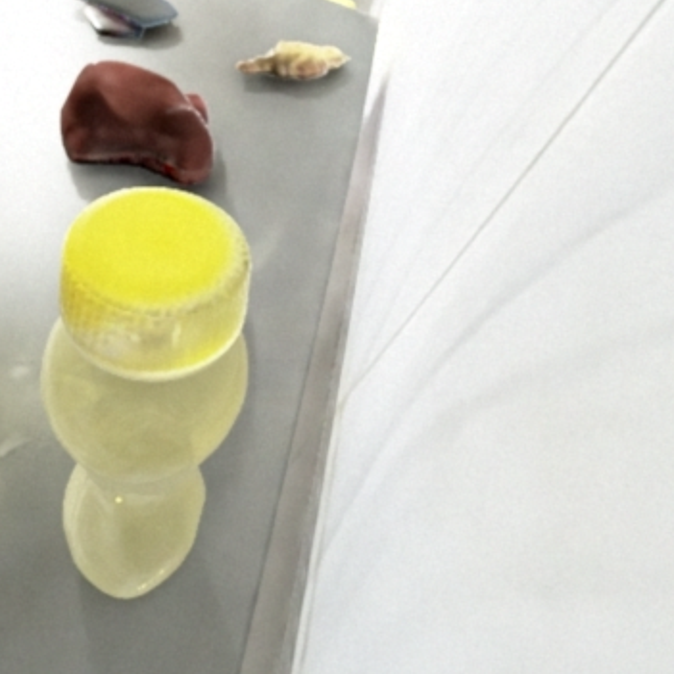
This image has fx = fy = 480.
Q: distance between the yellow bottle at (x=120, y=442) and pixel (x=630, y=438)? Around 0.088 meters, point to point.
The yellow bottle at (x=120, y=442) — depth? I'd estimate 0.088 meters.
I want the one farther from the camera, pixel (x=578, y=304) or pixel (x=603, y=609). pixel (x=578, y=304)
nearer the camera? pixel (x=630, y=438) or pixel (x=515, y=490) Going with pixel (x=630, y=438).
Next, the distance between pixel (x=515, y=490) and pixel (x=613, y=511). Straight line: 0.026 meters.
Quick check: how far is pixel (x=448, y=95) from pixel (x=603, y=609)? Around 0.270 meters.
